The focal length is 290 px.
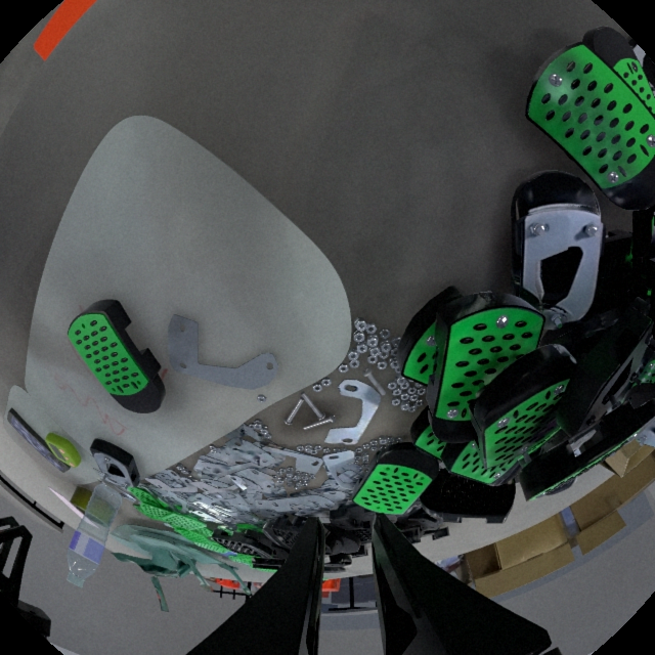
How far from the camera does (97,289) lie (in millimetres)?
177

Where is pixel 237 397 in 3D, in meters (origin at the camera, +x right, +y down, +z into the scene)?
(-0.075, 0.059, 0.230)

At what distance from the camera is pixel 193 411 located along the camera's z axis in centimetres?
24.3

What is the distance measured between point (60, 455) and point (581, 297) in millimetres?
667

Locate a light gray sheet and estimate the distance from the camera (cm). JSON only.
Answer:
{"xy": [123, 217], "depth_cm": 15.1}

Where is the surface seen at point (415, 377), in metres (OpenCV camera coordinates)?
(0.058, 0.033, 0.184)

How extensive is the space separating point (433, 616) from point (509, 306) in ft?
0.459

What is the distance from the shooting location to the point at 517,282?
167 mm

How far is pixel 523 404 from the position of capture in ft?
0.405

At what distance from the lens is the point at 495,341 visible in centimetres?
14.1

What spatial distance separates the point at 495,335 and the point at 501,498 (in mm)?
207

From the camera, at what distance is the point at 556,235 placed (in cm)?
13.0

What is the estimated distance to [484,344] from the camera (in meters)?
0.142

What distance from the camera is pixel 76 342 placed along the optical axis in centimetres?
18.0

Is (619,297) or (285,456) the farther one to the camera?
(285,456)

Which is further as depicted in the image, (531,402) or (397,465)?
(397,465)

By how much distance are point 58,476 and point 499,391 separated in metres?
0.838

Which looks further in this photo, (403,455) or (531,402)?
(403,455)
